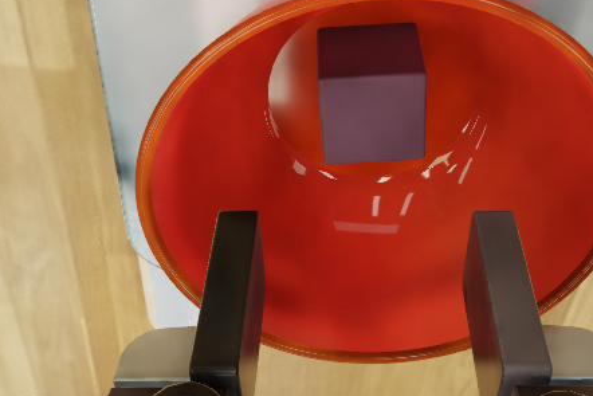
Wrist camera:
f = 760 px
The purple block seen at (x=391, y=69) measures 2.5 centimetres across.
